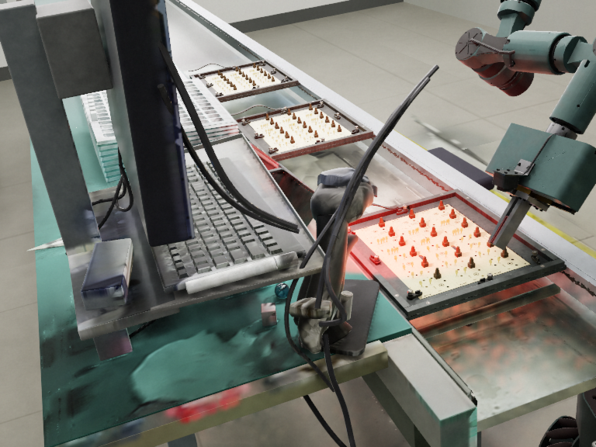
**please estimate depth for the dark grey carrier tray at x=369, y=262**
39 inches

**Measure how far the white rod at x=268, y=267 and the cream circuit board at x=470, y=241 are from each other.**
17 inches

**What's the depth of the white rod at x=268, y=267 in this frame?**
27 inches

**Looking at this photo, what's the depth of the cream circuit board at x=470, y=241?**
40 inches

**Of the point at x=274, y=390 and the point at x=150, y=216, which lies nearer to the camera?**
the point at x=150, y=216

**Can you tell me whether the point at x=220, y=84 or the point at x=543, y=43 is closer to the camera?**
the point at x=543, y=43

